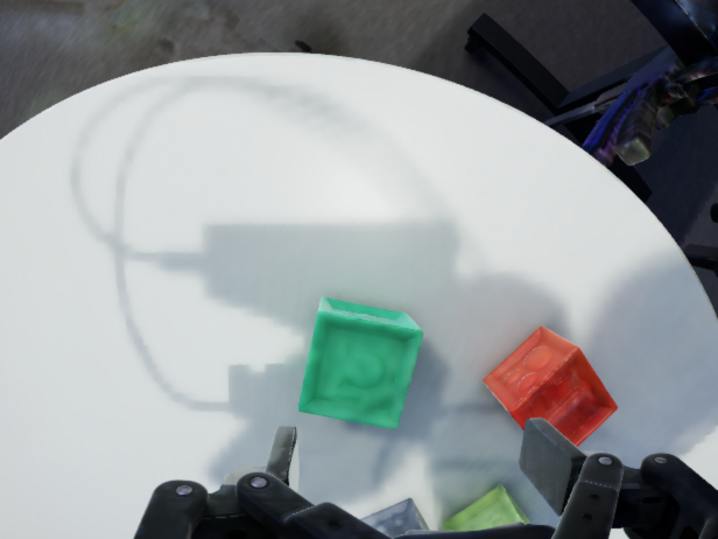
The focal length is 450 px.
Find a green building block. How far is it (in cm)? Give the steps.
Location: (337, 379)
Edges: (308, 353), (412, 374)
Span in the image = √((412 - 308)² + (374 - 353)²) = 106 px
Real span ≈ 5.3 cm
Depth = focal length × real span / span in the image = 450 × 5.3 / 106 = 22.5 cm
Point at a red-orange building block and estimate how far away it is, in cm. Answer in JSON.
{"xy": [534, 387], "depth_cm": 22.1}
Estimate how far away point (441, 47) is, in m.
0.929
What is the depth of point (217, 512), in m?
0.099
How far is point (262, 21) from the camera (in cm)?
92.5
